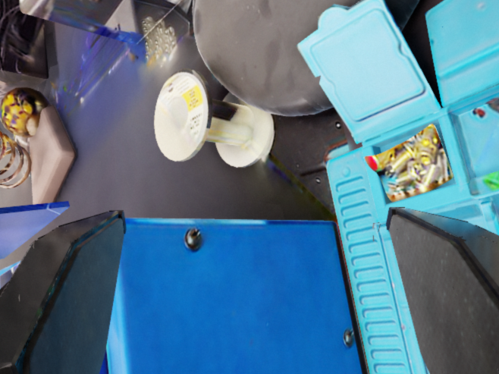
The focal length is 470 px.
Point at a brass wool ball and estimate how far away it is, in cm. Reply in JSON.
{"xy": [25, 106], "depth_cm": 52.5}
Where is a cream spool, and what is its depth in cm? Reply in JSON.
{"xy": [184, 106], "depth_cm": 27.0}
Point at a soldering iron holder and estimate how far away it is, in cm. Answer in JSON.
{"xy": [55, 143], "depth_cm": 50.2}
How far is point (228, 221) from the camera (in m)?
0.198
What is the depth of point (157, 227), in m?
0.173
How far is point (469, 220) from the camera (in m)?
0.197
